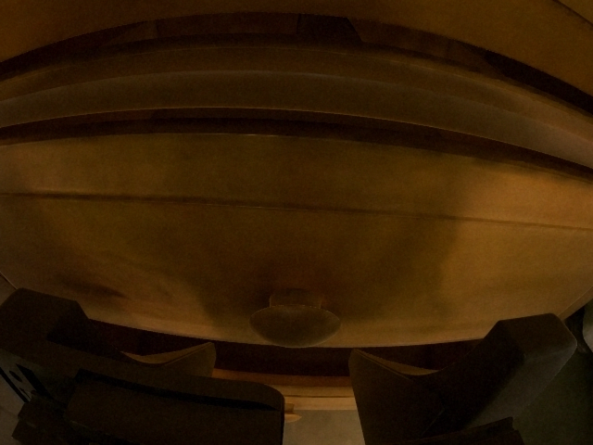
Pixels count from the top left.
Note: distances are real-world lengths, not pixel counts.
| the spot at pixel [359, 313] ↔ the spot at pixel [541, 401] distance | 75.9cm. |
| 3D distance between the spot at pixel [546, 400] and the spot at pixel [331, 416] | 56.2cm. |
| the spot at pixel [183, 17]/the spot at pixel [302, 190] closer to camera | The spot at pixel [302, 190]. |
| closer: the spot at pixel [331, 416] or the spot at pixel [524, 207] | The spot at pixel [524, 207]. |
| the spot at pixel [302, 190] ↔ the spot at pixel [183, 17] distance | 43.3cm. |
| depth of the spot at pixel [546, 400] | 48.0cm. |
